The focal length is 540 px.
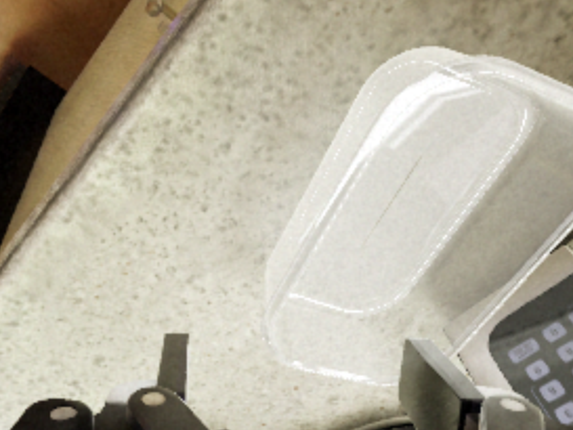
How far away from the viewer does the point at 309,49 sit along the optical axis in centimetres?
29.4

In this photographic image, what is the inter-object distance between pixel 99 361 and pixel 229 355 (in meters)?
0.099

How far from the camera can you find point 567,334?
320 millimetres

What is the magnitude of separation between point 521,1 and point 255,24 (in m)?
0.133

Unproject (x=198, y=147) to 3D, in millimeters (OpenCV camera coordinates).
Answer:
(-52, -36, 309)

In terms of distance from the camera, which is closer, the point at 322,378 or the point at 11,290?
the point at 11,290

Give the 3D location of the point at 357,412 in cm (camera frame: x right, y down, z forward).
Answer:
(5.9, 17.3, 46.6)

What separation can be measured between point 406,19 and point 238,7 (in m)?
0.085

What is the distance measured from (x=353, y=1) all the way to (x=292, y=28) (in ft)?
0.102

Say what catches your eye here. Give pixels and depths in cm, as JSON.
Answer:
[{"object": "clear container", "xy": [441, 244], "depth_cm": 37.9}]

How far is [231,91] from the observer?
29.6 centimetres

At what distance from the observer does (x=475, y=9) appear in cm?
30.1

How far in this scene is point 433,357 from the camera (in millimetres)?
153

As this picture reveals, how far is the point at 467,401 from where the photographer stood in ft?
0.428

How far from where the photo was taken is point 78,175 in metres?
0.303

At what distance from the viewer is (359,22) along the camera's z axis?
11.50 inches
